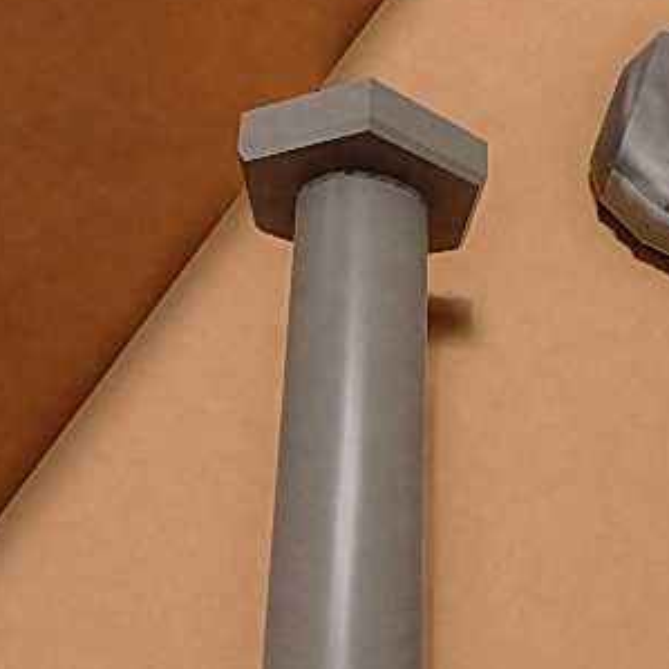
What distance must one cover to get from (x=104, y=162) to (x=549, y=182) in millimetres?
76

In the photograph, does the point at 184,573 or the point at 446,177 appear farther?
the point at 184,573

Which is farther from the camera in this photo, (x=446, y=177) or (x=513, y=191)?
(x=513, y=191)

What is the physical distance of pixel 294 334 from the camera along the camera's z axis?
7.9cm

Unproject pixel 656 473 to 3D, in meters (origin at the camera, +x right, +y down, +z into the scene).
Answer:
(0.055, 0.024, 0.104)

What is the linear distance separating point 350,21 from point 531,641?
121mm

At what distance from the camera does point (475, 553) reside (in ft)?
0.342

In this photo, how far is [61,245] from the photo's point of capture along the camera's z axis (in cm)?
10.5

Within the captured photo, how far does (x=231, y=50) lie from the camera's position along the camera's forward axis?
0.116 meters

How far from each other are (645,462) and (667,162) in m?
0.050

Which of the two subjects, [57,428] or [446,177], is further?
[57,428]

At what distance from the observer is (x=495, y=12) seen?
0.143 m

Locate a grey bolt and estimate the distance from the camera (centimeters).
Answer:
(363, 159), 8.0 centimeters

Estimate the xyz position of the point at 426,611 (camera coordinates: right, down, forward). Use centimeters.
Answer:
(1.5, 4.5, 10.3)

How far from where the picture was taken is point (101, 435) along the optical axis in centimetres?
12.3

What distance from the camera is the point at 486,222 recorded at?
126 millimetres

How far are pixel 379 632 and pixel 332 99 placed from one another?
5.7 cm

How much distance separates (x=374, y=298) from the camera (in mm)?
76
